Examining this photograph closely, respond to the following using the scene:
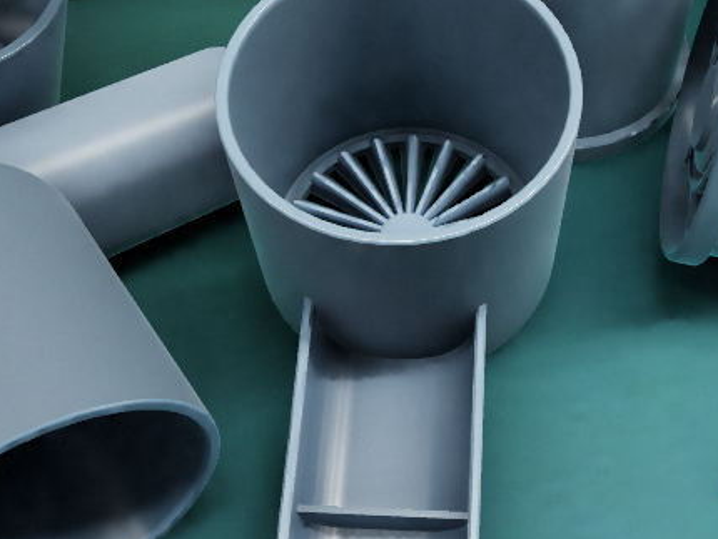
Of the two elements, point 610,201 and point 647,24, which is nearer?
point 647,24

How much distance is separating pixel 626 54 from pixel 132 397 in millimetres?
123

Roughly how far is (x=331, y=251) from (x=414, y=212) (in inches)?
2.27

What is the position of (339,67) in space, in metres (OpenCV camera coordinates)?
(-0.004, -0.040, 0.218)

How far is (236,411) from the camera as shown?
21.4 centimetres

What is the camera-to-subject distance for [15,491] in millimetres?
204

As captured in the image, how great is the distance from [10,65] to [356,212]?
73 millimetres

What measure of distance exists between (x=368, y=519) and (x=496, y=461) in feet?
0.103

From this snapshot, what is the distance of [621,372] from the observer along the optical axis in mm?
213

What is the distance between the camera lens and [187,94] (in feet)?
0.702

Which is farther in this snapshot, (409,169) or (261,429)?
(409,169)

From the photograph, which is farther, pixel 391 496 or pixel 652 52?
pixel 652 52

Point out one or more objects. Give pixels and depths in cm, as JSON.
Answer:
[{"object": "gray housing", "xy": [299, 97], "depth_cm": 21.7}]

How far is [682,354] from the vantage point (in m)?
0.214

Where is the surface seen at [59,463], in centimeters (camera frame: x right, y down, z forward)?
(-5.5, 3.6, 20.6)

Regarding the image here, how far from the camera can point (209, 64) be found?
0.219 meters

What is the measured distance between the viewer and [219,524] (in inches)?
7.93

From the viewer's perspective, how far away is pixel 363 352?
20.7cm
